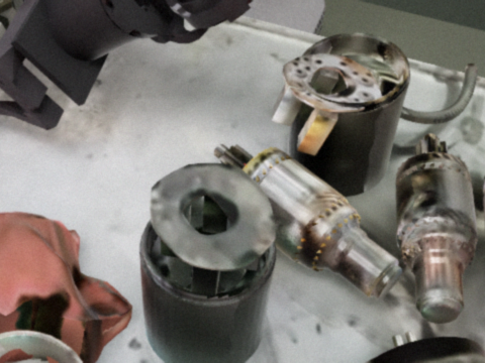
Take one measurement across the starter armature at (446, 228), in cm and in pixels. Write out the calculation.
True span ≈ 5.1 cm
Endpoints: (396, 229), (476, 228)
Apparent span = sqrt((476 - 396)^2 + (229 - 228)^2) = 80 px
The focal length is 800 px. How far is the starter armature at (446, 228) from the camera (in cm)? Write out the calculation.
Depth = focal length * true span / apparent span = 800 * 5.1 / 80 = 51.0 cm
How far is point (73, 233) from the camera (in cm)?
55.9
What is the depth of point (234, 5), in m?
0.47
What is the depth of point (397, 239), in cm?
53.9
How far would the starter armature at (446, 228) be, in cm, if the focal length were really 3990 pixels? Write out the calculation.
Depth = focal length * true span / apparent span = 3990 * 5.1 / 80 = 254.4 cm
